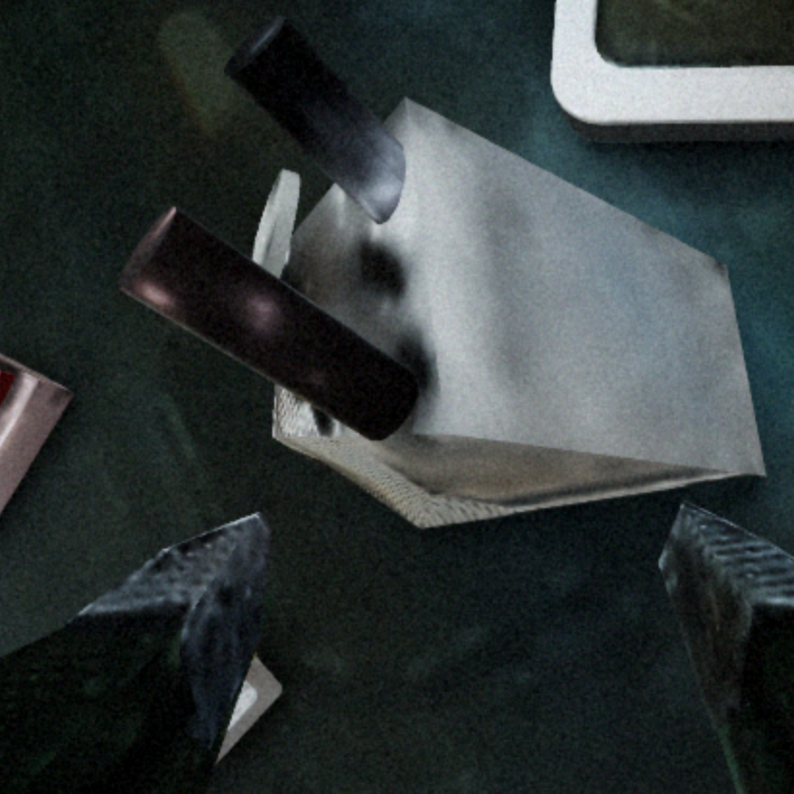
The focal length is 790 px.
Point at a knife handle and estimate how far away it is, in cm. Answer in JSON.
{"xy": [329, 358], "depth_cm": 14.0}
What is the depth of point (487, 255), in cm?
17.0
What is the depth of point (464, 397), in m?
0.15
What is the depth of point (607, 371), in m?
0.20
